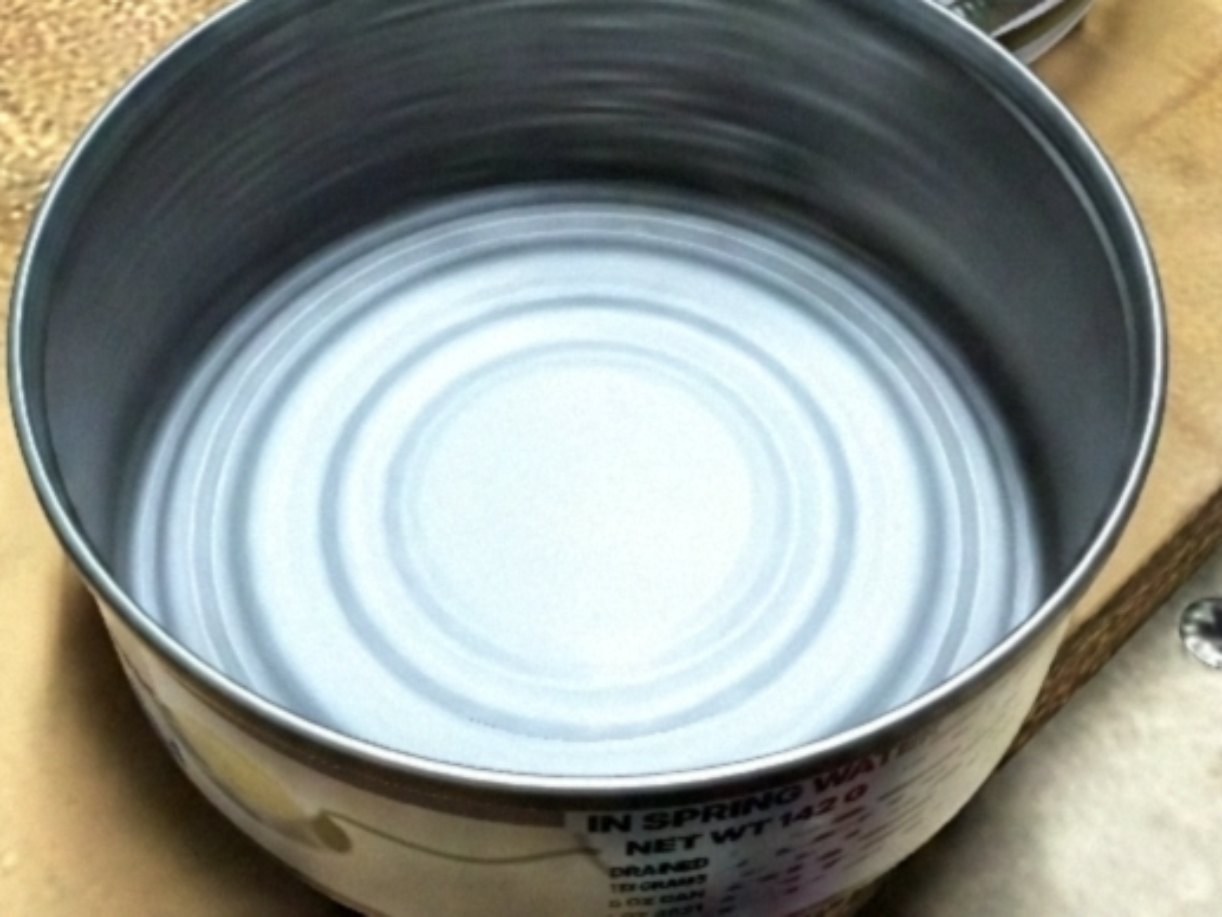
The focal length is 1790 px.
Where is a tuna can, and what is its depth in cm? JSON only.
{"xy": [800, 324], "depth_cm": 17.4}
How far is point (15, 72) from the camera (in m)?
0.200
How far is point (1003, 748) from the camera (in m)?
0.140
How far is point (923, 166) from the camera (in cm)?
16.8
